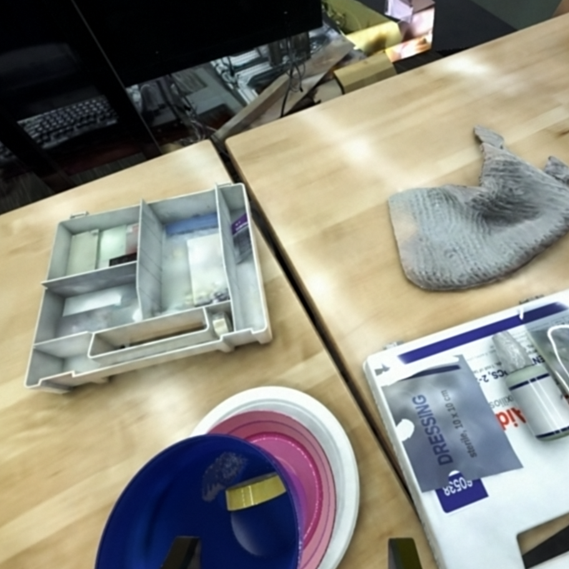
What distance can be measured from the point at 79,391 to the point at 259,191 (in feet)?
1.014

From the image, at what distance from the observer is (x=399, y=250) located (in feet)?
1.265

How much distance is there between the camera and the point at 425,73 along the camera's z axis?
0.545 m

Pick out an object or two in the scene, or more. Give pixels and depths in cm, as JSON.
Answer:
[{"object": "yellow tape roll", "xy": [243, 498], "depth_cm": 25.0}, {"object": "gray knitted cloth", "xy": [506, 217], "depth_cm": 36.4}, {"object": "dressing packet", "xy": [438, 400], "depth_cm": 28.3}]

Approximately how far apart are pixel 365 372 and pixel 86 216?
1.231ft

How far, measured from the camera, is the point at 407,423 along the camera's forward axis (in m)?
0.283

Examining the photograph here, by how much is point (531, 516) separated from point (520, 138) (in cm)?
46.4

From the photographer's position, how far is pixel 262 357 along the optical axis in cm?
36.1

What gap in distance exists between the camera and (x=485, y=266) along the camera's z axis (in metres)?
0.354

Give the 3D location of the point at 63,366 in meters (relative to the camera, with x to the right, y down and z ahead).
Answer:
(-0.227, 0.084, 0.393)

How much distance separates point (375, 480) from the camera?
11.53 inches

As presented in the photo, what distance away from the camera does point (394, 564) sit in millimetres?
85

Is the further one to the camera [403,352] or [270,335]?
[270,335]

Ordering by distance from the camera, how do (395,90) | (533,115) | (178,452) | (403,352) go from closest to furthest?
(178,452) → (403,352) → (533,115) → (395,90)

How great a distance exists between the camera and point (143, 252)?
1.290 feet

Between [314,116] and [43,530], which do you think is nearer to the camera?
[43,530]

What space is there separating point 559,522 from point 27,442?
1.565 feet

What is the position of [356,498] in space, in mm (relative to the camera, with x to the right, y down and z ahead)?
(59, 167, 269)
